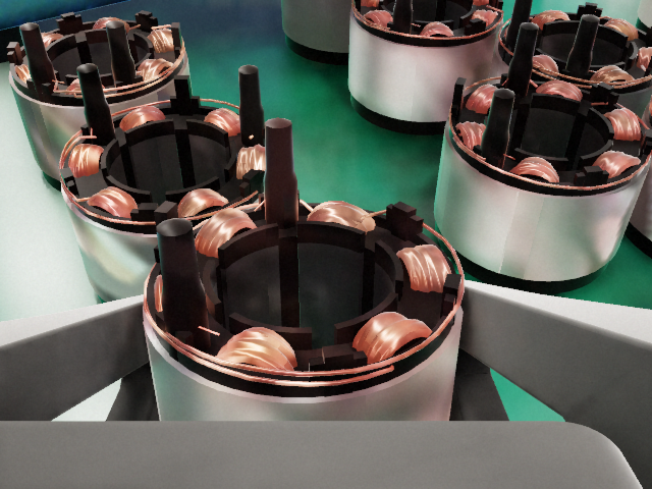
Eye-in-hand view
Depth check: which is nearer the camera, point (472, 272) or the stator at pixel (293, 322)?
The stator at pixel (293, 322).
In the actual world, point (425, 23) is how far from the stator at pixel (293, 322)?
12.1 cm.
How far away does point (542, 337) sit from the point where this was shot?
7.2 cm.
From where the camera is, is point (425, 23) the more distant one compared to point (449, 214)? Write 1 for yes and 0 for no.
1
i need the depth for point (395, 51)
21.2 cm.
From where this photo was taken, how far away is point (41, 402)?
7.3 cm.
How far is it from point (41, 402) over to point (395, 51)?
16.6 cm.
